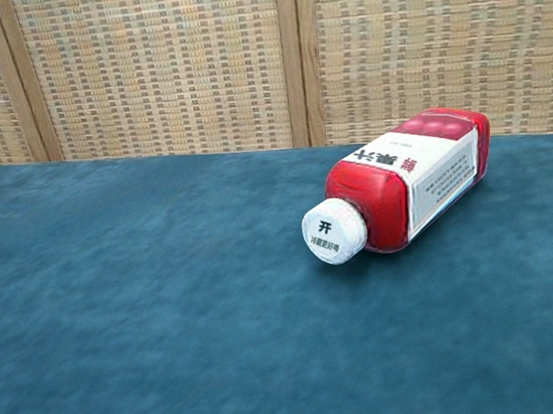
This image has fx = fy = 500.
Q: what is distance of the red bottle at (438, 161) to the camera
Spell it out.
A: thirty-five centimetres
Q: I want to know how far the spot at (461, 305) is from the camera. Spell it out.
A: twenty-nine centimetres
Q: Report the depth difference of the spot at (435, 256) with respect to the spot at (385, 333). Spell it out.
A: six centimetres
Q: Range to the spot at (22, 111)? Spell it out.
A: ninety-seven centimetres
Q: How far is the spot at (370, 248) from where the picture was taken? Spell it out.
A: thirty-four centimetres
